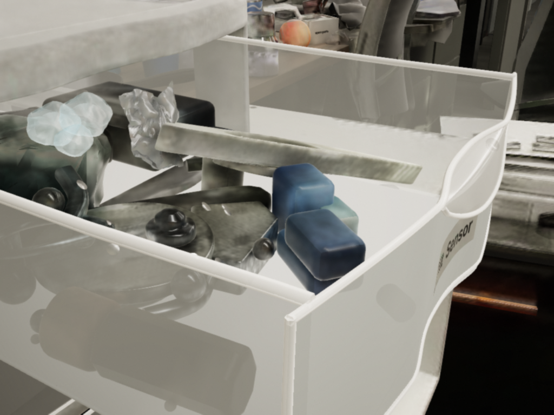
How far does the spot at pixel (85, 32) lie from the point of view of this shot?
6.8 inches

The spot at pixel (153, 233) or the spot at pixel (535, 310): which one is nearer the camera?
The spot at pixel (153, 233)

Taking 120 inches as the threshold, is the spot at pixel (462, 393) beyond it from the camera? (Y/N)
N

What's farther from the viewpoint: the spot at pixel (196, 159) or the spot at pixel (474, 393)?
The spot at pixel (474, 393)

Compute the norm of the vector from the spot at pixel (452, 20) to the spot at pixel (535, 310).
42.0 inches

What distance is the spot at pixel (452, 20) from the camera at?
72.2 inches

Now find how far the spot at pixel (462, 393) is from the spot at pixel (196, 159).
46.3 inches

